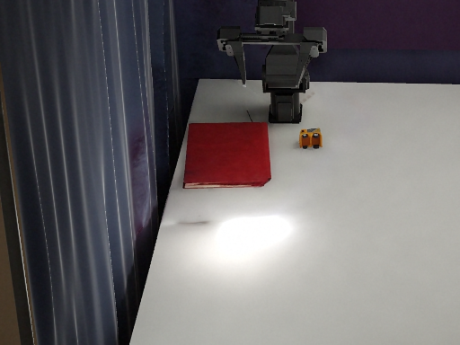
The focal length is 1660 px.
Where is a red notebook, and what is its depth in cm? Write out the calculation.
Position in the image: (240, 149)
Edges: (186, 152), (269, 151)
Span in the image = √((269 − 186)² + (152 − 151)²) = 83 px
Actual span ≈ 15.9 cm
Depth = focal length × actual span ÷ span in the image = 1660 × 15.9 ÷ 83 = 318.0 cm
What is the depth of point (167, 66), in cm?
331.1
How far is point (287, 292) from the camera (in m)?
2.811
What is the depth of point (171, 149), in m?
3.399
